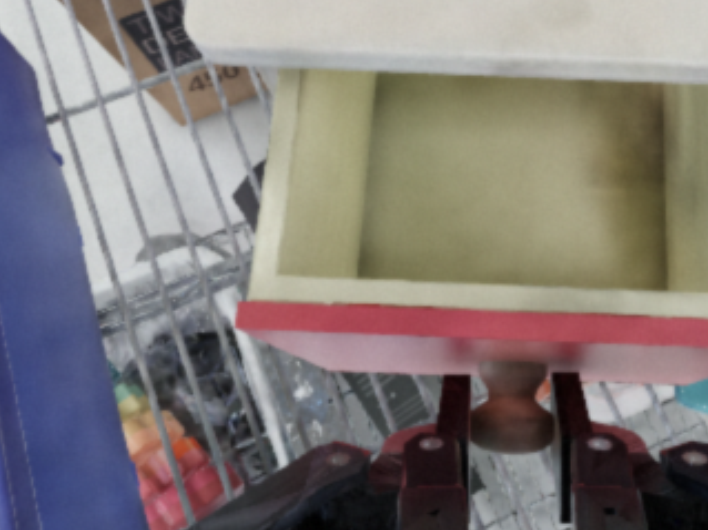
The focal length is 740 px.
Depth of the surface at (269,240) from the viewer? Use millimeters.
163
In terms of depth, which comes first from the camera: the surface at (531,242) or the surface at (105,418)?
surface at (531,242)
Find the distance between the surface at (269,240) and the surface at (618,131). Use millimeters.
140
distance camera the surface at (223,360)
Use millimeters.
854
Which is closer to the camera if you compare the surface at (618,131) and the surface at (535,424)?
surface at (535,424)
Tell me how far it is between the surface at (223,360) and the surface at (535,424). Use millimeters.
705
